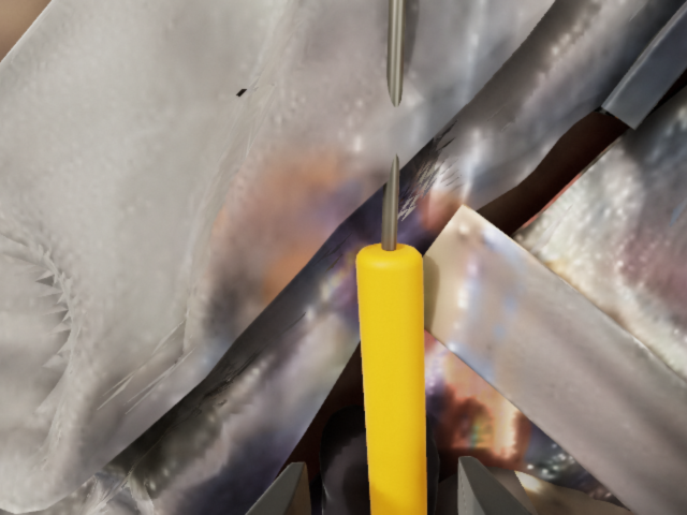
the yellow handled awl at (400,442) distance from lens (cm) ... 10.8
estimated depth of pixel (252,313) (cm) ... 9.5
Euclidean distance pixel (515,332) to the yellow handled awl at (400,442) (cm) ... 2.9
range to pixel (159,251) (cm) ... 9.3
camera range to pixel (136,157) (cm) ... 9.0
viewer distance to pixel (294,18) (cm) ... 9.0
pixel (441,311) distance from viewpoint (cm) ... 10.5
